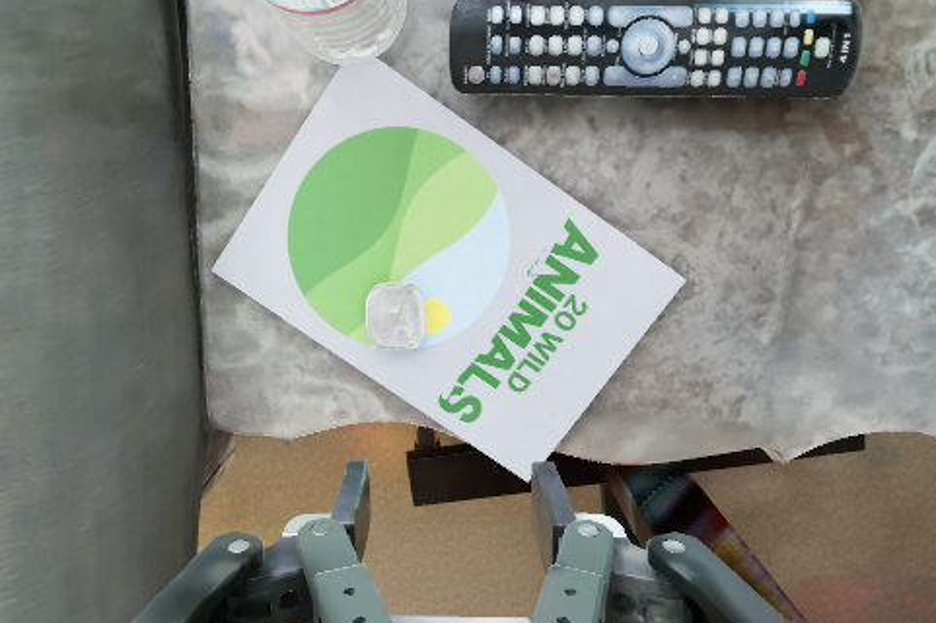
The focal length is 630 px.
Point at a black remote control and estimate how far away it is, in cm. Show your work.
Location: (645, 37)
Edge pixels: (448, 43), (862, 48)
Apparent size = sqrt((862 - 448)**2 + (48 - 43)**2) = 414 px
Real size ~ 20.5 cm
Depth = focal length * real size / apparent size = 630 * 20.5 / 414 = 31.2 cm
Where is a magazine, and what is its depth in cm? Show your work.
Location: (501, 347)
Edge pixels: (282, 156), (610, 376)
Apparent size = sqrt((610 - 282)**2 + (376 - 156)**2) = 395 px
Real size ~ 22.8 cm
Depth = focal length * real size / apparent size = 630 * 22.8 / 395 = 36.4 cm
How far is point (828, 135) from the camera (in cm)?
34.9
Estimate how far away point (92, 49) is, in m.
0.267
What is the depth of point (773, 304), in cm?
36.6
